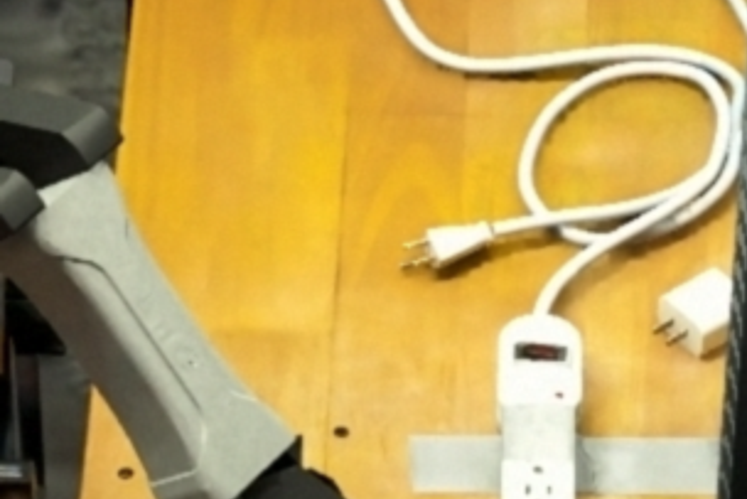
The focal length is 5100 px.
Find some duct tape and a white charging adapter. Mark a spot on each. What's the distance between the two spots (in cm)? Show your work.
Duct tape: pixel (622, 455), depth ≈ 305.3 cm
White charging adapter: pixel (684, 310), depth ≈ 310.8 cm
Gap in the image plane ≈ 9.4 cm
Depth gap = 310.8 - 305.3 = 5.5 cm
Straight-line distance = √(gap in the image plane² + depth gap²) = √(9.4² + 5.5²) = 10.9 cm
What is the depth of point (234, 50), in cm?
330.1
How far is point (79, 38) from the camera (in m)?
4.436
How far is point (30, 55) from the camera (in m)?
4.416
